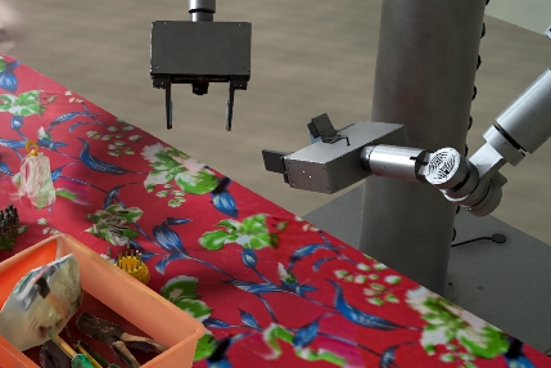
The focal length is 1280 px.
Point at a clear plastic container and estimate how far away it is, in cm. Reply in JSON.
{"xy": [31, 198], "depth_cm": 192.0}
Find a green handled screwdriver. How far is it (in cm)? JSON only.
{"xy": [86, 366], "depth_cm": 158.3}
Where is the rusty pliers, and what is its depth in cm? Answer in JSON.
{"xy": [87, 322], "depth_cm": 165.9}
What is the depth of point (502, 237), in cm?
239.5
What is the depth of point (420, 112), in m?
1.997
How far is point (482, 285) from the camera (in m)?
2.279
